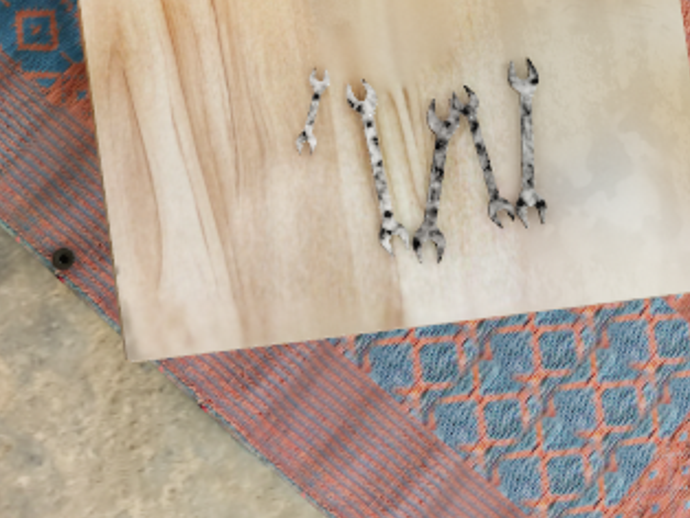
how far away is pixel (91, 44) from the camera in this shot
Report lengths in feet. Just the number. 7.7
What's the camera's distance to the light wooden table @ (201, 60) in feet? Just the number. 7.8
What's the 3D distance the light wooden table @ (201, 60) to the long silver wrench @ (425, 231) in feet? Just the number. 0.9
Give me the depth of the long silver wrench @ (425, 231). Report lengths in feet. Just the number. 7.9
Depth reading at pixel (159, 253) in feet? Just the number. 7.7
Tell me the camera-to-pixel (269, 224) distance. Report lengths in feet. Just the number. 7.8
